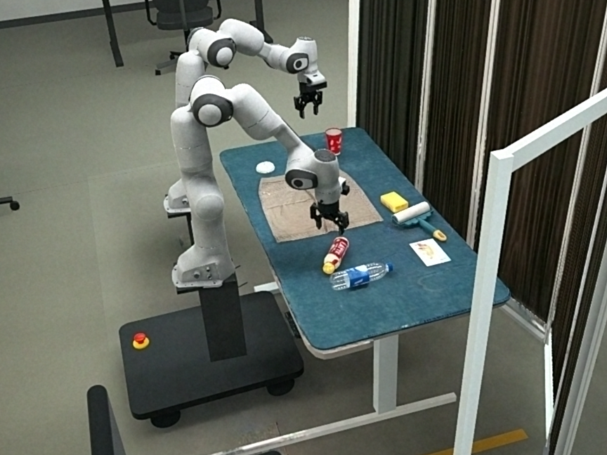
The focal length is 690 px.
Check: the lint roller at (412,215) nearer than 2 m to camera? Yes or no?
No
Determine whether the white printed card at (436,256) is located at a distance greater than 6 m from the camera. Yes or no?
No
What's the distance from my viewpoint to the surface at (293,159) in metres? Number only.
2.31
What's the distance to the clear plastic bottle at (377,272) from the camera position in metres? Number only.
2.38
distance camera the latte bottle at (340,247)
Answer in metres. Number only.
2.50
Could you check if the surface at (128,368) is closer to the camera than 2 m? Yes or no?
No
